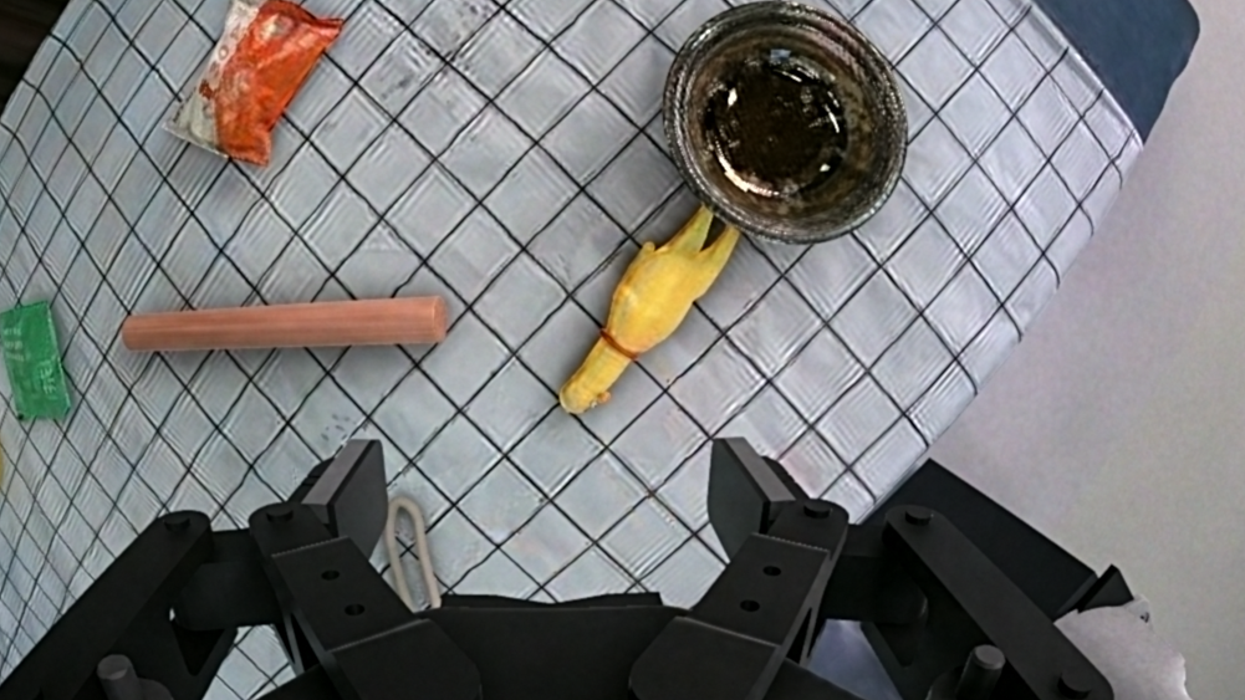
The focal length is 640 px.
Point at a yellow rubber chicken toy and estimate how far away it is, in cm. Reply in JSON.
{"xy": [638, 301], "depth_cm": 32.6}
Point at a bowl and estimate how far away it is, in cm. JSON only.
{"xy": [779, 124], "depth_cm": 33.5}
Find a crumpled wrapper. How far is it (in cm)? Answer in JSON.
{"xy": [217, 119], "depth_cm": 34.2}
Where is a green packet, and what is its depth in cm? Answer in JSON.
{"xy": [24, 368], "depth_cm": 39.7}
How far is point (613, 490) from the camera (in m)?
0.37
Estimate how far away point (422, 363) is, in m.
0.38
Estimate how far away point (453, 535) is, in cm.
38.5
